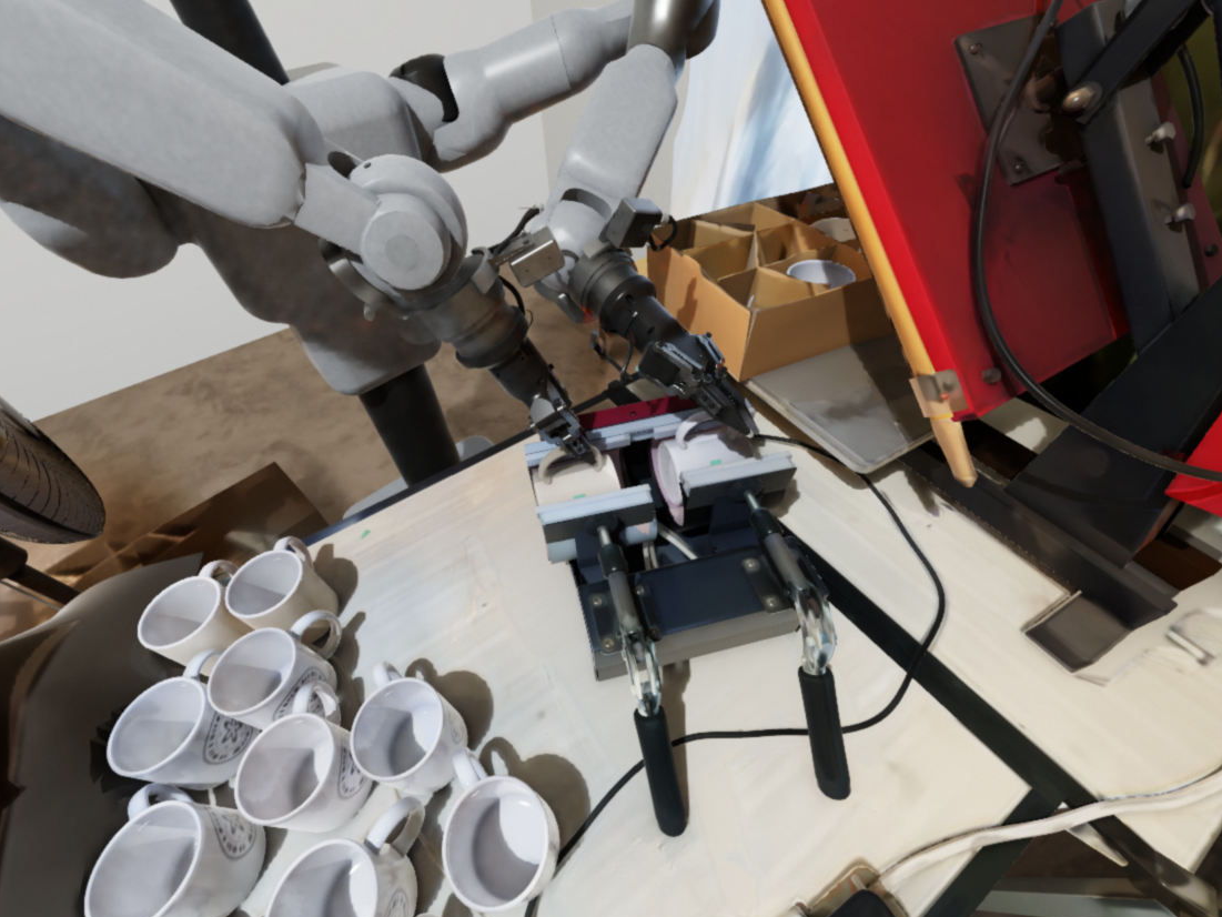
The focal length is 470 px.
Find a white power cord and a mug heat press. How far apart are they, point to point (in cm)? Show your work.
White power cord: at (1179, 798), depth ~ 41.6 cm
Mug heat press: at (692, 553), depth ~ 57.5 cm
Gap across the image ~ 43.0 cm
Depth gap = 57.5 - 41.6 = 15.9 cm
Straight-line distance = sqrt(gap across the image**2 + depth gap**2) = sqrt(43.0**2 + 15.9**2) = 45.8 cm
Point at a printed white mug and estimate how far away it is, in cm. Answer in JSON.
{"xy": [502, 846], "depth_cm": 43.4}
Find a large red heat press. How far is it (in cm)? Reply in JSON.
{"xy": [988, 215], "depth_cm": 42.2}
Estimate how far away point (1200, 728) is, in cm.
45.6
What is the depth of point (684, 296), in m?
0.703
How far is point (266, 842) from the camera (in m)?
0.456
